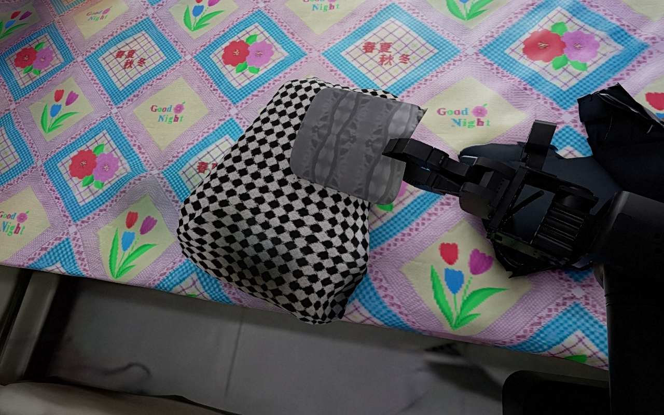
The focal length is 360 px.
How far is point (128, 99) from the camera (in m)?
0.938
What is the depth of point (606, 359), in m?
0.541
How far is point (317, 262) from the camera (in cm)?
57.7
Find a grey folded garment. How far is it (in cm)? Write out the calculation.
Pixel: (328, 160)
Endpoints: (338, 190), (371, 95)
Apparent span = √((371 − 338)² + (190 − 95)²) = 101 px
Actual span ≈ 16.7 cm
Depth = focal length × actual span ÷ apparent span = 360 × 16.7 ÷ 101 = 59.5 cm
